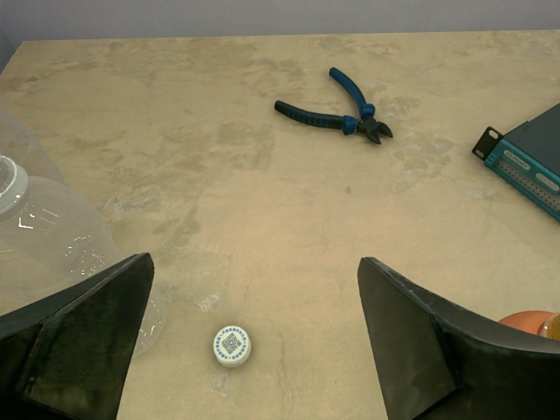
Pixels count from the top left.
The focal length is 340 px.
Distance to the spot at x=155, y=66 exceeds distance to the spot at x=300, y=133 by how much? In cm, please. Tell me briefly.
Something like 7.5 cm.

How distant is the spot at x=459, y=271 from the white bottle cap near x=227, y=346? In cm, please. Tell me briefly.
My estimate is 22.8 cm.

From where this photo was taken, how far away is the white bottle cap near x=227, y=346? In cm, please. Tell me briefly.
I'd say 27.3 cm.

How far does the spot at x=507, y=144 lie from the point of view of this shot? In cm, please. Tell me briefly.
Maybe 36.8 cm.

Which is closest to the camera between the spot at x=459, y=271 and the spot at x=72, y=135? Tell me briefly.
That's the spot at x=459, y=271.

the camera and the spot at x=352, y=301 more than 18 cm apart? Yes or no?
Yes.

